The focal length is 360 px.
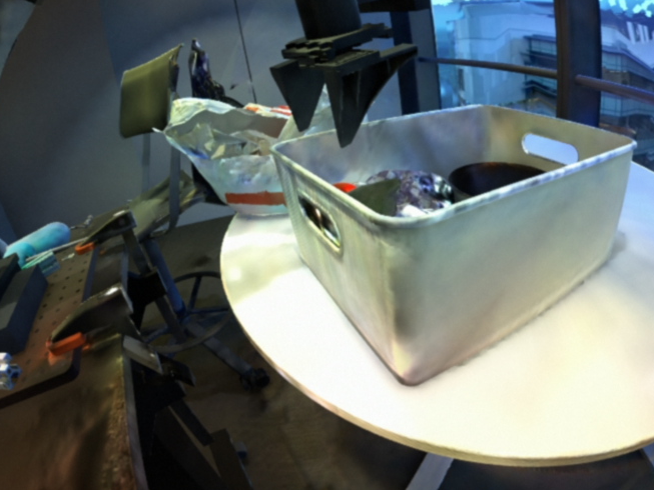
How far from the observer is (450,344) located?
27.9 centimetres

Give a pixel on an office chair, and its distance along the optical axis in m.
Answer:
[137,115], 1.061 m

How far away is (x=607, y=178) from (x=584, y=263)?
0.341 ft

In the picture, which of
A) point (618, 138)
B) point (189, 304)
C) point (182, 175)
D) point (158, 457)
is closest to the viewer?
point (618, 138)

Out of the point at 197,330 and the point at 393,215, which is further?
the point at 197,330

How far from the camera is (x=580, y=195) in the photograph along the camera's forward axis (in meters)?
0.271

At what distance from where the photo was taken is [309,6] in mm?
270

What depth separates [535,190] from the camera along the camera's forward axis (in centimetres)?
23.6

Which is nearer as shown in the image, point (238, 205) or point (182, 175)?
point (238, 205)

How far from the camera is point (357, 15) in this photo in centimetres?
28.4

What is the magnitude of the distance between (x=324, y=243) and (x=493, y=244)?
16.0cm

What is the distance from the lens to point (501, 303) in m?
0.283

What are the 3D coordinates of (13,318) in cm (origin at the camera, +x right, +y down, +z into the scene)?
(-31.8, 7.2, 25.6)

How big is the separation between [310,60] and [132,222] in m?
0.338

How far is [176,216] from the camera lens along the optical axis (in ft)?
3.219

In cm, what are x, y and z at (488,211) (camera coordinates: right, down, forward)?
(10.9, -2.3, 22.3)

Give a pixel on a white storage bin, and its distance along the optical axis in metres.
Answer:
(482, 276), 0.253 metres

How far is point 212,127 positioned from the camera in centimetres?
69.7

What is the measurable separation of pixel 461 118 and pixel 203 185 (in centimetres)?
84.3
